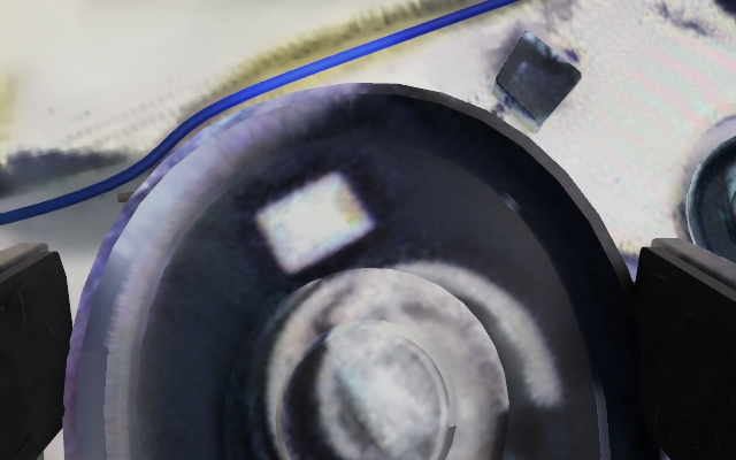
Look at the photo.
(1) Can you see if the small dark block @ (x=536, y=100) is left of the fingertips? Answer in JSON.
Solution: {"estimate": false}
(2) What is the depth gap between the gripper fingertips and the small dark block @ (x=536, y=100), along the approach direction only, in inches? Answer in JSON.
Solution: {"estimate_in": 5.4}
